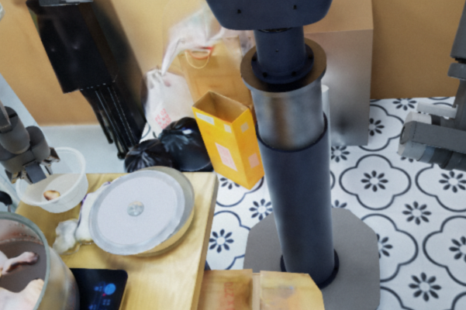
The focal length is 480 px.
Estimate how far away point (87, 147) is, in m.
2.571
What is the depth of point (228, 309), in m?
1.078
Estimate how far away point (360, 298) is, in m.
1.635
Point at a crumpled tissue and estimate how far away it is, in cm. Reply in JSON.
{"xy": [69, 244], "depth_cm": 107.1}
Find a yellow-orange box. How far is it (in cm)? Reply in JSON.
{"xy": [229, 137], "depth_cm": 181.2}
